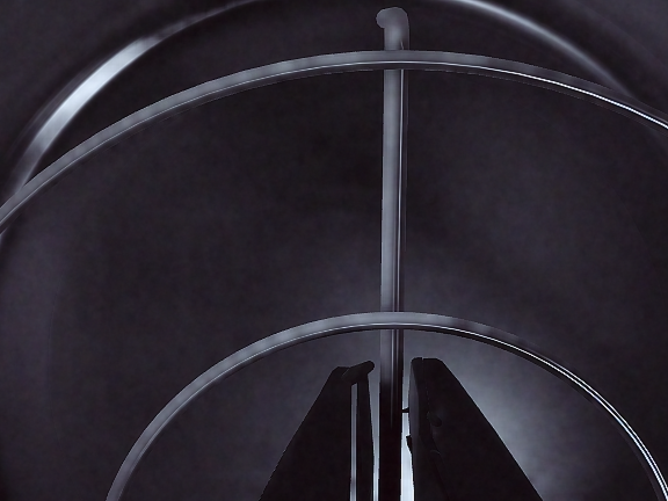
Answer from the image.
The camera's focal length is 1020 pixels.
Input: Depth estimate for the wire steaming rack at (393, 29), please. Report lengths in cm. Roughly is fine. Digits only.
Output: 9
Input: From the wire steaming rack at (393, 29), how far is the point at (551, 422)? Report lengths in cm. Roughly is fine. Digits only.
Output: 10
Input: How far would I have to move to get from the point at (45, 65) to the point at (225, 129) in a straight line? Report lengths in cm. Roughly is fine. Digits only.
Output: 3
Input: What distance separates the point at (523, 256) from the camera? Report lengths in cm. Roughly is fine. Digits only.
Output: 17
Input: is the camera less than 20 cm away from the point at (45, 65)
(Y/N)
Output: Y
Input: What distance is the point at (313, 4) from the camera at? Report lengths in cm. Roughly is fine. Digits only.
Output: 16
